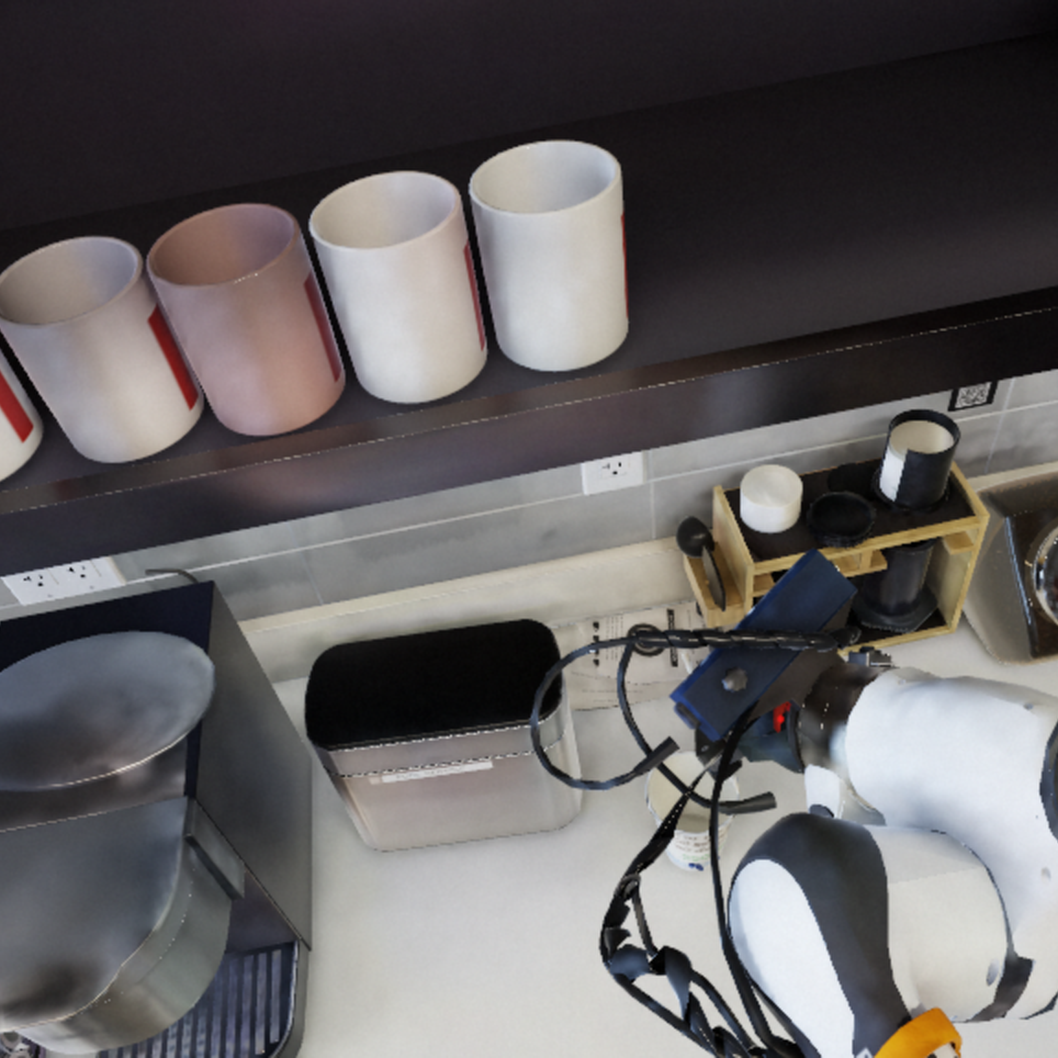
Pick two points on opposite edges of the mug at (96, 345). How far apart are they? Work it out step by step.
Physical span ≈ 12.3 cm
Edges: (46, 246), (151, 455)
Span in pixels = √((151 − 46)² + (455 − 246)²) = 234 px
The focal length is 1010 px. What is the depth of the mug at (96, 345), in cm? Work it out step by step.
Depth = focal length × physical span ÷ span in pixels = 1010 × 12.3 ÷ 234 = 53.1 cm
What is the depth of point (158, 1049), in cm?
92.5
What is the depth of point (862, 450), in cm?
113.0
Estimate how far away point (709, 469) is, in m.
1.11
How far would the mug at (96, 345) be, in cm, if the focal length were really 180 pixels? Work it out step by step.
Depth = focal length × physical span ÷ span in pixels = 180 × 12.3 ÷ 234 = 9.5 cm
